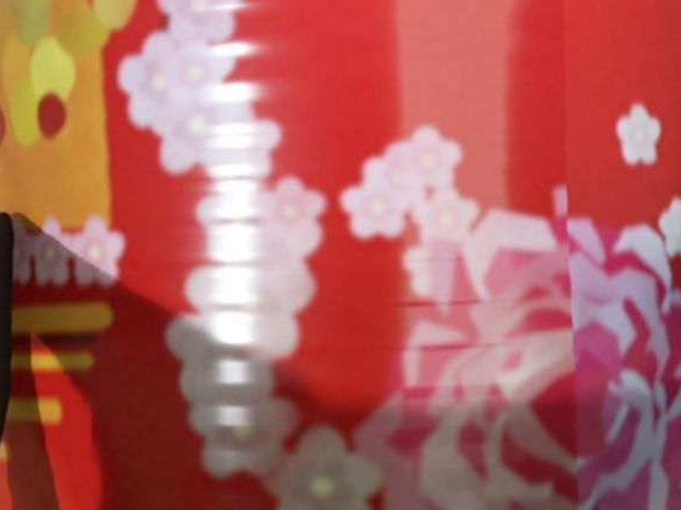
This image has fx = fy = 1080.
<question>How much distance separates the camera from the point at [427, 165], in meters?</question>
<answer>0.111 m</answer>
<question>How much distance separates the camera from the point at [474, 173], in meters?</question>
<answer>0.113 m</answer>
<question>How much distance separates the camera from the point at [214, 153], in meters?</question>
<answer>0.113 m</answer>
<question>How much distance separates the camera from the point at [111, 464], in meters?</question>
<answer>0.119 m</answer>
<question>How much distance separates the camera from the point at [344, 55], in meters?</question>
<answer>0.111 m</answer>
